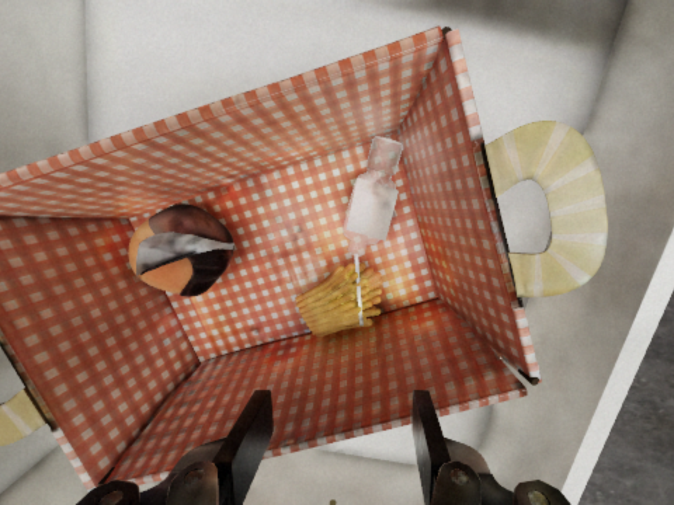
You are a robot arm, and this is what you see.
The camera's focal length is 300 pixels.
From where this photo was taken, how far away is the small plastic bottle seen at 365,205? Measure in mm.
206

Does the spot at pixel 605,314 fall at a range of less than 73 mm from the camera?
No

Tell me how far into the scene the yellow toy fries seen at 323,313 sits, measured from the camera. Measure in mm.
228

Which lies at the greater depth: the spot at pixel 62,465 or the spot at pixel 336,286?
spot at pixel 62,465

Estimate depth: the spot at pixel 79,195. Measure in mm.
185

